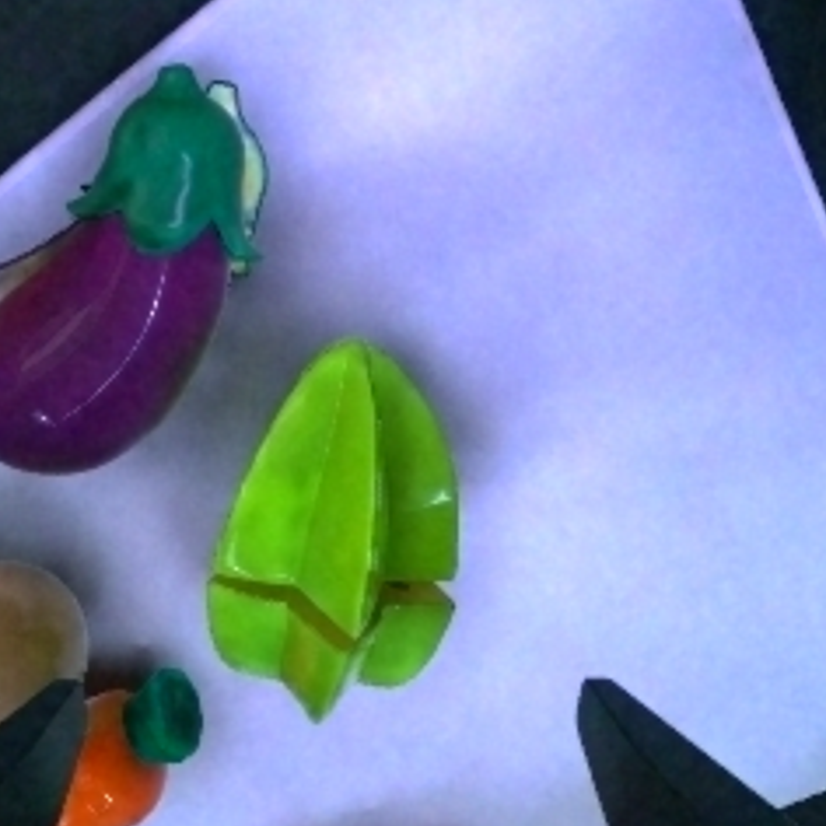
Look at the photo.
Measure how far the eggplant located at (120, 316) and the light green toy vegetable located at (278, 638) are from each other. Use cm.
7cm.
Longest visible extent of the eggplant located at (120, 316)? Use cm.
7cm.
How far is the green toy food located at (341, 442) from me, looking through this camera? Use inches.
5in.
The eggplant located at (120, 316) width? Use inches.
1in.
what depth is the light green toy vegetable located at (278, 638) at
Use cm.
13cm.
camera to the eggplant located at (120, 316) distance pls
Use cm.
10cm.
